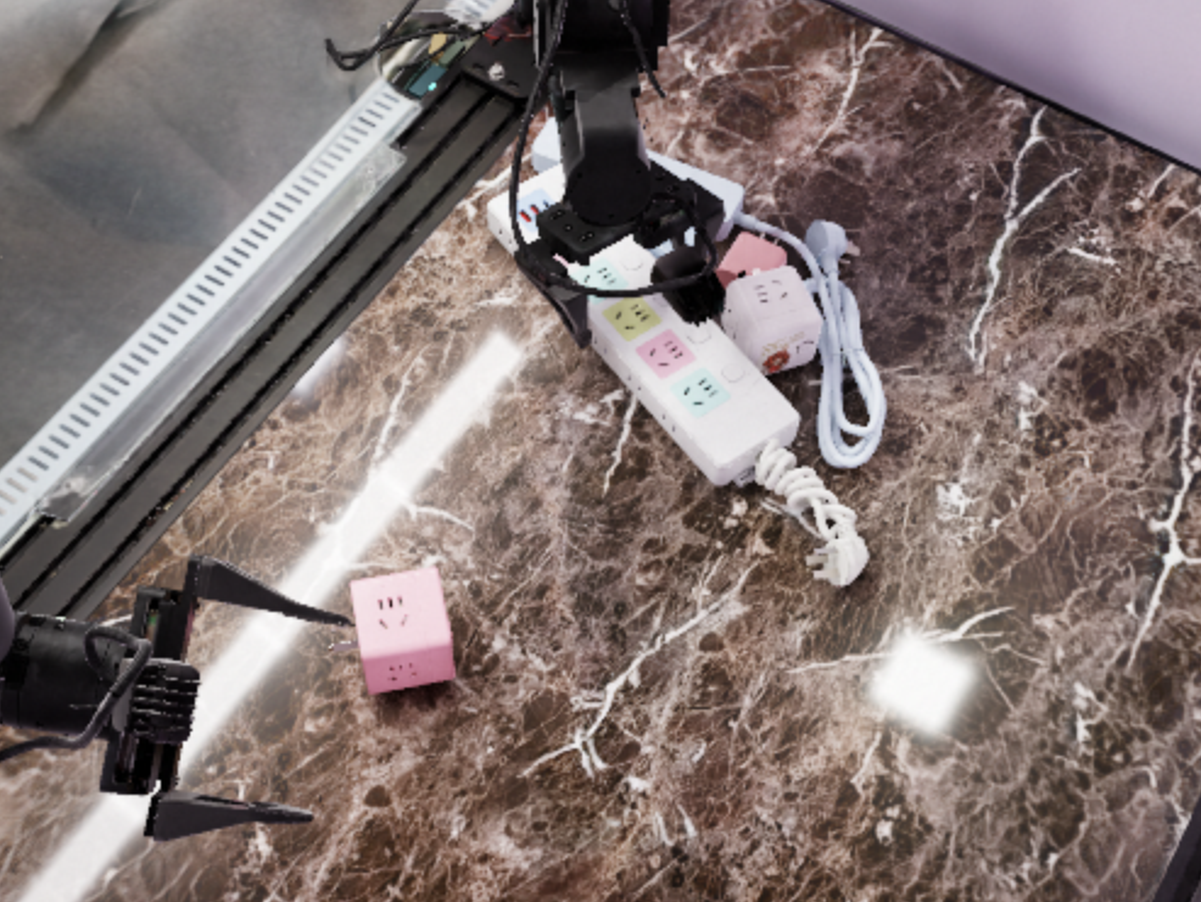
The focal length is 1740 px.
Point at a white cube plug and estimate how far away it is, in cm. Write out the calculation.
Position in the image: (785, 318)
Opposite edges: (748, 275), (793, 366)
Span in the image = sqrt((793 - 748)^2 + (366 - 275)^2) = 102 px
Real span: about 7.8 cm
Depth = focal length * real span / span in the image = 1740 * 7.8 / 102 = 133.1 cm
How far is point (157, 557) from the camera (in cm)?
121.8
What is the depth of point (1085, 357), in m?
1.35
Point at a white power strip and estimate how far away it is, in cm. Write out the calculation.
Position in the image: (719, 403)
Opposite edges: (694, 462), (774, 390)
Span in the image = sqrt((774 - 694)^2 + (462 - 390)^2) = 108 px
Real span: about 8.0 cm
Depth = focal length * real span / span in the image = 1740 * 8.0 / 108 = 128.9 cm
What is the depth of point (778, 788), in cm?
115.2
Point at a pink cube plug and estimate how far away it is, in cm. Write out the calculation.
Position in the image: (412, 600)
Opposite edges: (379, 577), (399, 689)
Span in the image = sqrt((399 - 379)^2 + (689 - 577)^2) = 114 px
Real span: about 7.8 cm
Depth = focal length * real span / span in the image = 1740 * 7.8 / 114 = 119.1 cm
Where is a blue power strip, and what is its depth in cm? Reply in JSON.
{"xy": [831, 245], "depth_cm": 136.0}
